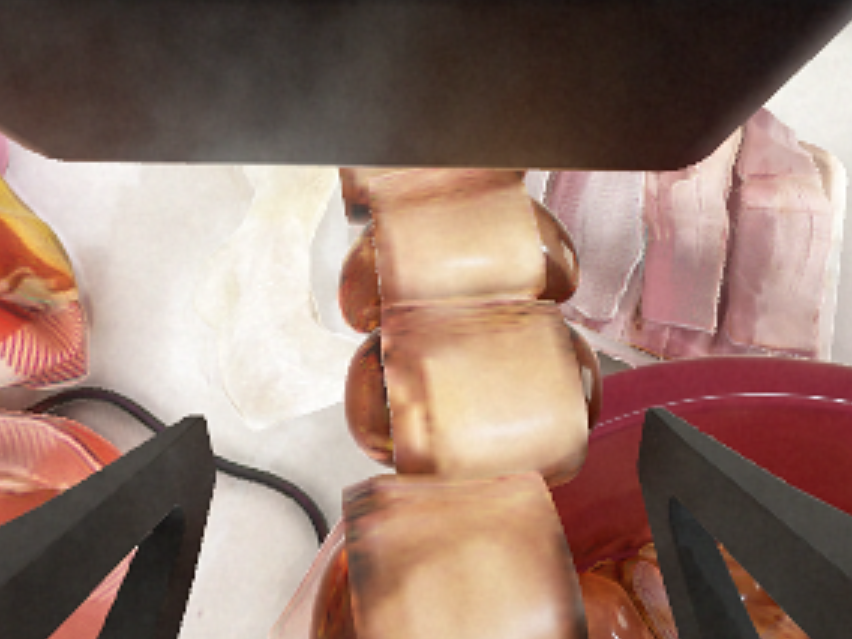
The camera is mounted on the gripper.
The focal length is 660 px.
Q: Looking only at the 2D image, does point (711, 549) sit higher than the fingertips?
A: No.
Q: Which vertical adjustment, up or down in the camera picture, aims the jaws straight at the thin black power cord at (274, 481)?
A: That's a move down.
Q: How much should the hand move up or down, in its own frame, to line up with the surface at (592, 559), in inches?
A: You'd move 4.9 in down.
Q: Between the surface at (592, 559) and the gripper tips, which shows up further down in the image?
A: The surface at (592, 559) is further down in the image.
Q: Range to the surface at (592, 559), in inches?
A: The surface at (592, 559) sits about 9.4 in away.
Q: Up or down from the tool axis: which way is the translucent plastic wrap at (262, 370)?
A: The gripper should go down.
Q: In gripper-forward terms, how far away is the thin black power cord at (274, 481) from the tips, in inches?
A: About 4.4 in.
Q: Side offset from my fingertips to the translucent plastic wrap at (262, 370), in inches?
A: My estimate is 2.7 in to the left.
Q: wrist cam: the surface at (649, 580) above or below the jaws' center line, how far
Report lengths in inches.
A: Should be 4.7 in down.
